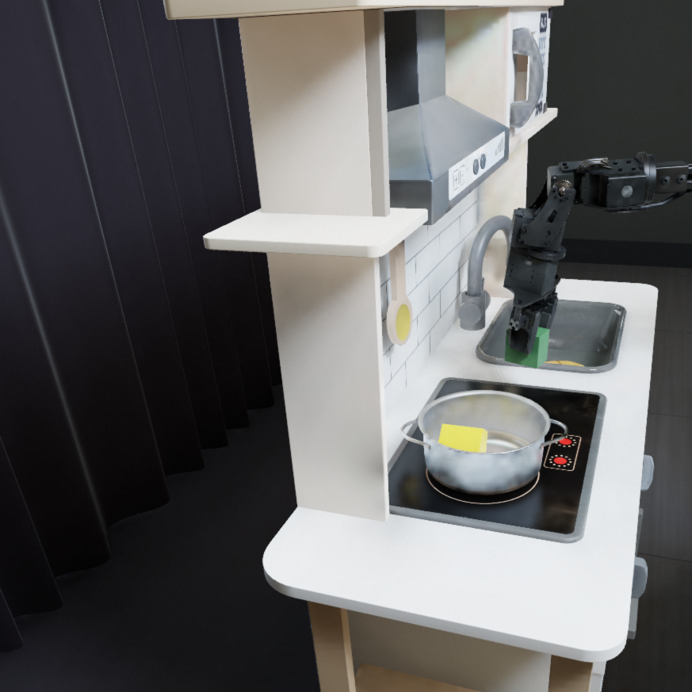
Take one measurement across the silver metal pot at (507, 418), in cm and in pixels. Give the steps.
Real size ~ 12.6 cm
Edges: (432, 401), (534, 477)
Size in pixels = sqrt((534 - 432)**2 + (477 - 401)**2) = 127 px
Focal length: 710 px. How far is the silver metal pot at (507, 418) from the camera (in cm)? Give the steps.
Depth = focal length * real size / size in pixels = 710 * 12.6 / 127 = 70.4 cm
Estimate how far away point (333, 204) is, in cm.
49.8
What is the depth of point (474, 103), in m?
0.733
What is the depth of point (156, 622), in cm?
130.4
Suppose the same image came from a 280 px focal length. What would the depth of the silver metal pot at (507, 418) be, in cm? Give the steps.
Depth = focal length * real size / size in pixels = 280 * 12.6 / 127 = 27.8 cm
